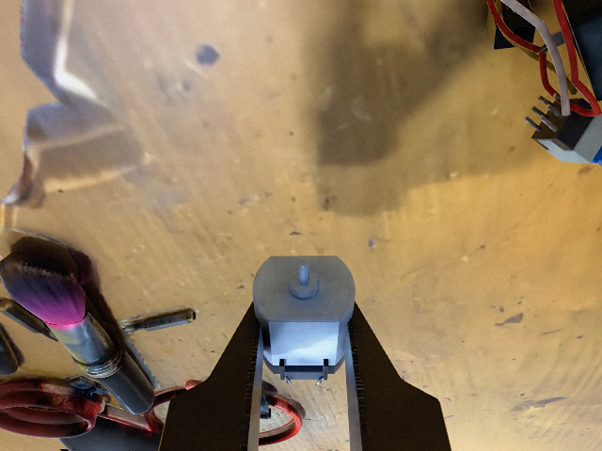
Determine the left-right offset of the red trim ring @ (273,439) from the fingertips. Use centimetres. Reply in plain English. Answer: To be in line with the red trim ring @ (273,439), the fingertips should slide 1.4 centimetres to the left.
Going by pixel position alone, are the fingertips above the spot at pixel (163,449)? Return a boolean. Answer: True.
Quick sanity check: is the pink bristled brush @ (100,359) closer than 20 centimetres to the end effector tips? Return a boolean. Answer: true
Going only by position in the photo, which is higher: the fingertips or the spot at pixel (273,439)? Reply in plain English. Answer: In the photo, the fingertips appear higher than the spot at pixel (273,439).
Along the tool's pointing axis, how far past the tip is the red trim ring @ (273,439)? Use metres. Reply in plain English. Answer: The fingertips would draw even with the red trim ring @ (273,439) after a forward move of 0.095 metres.
